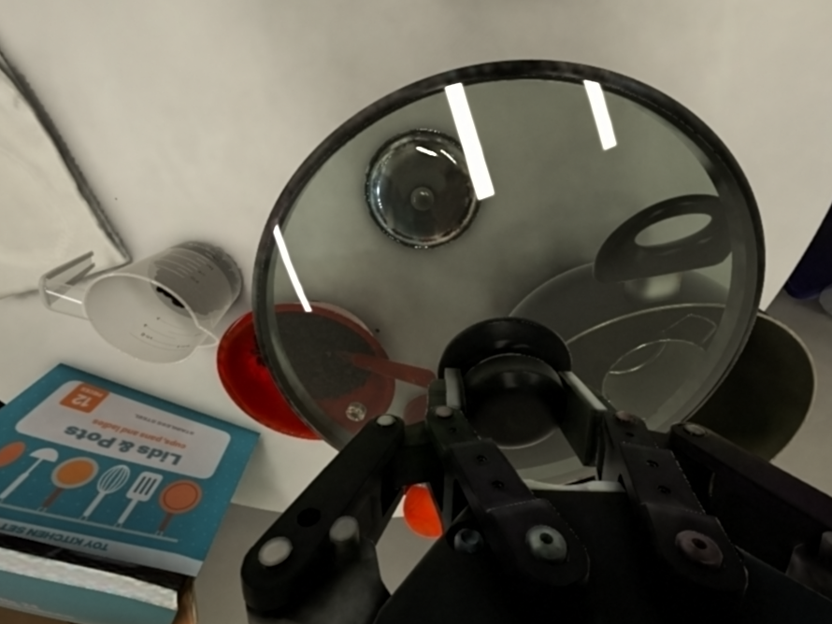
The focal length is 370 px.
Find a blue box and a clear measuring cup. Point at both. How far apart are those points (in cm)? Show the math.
Blue box: at (81, 495), depth ≈ 32.9 cm
Clear measuring cup: at (123, 309), depth ≈ 30.0 cm
Gap across the image ≈ 17.9 cm
Depth gap = 32.9 − 30.0 = 2.9 cm
Distance = √(gap across the image² + depth gap²) = √(17.9² + 2.9²) = 18.1 cm
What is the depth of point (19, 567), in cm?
27.7
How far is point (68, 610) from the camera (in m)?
0.301
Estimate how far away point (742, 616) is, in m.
0.060
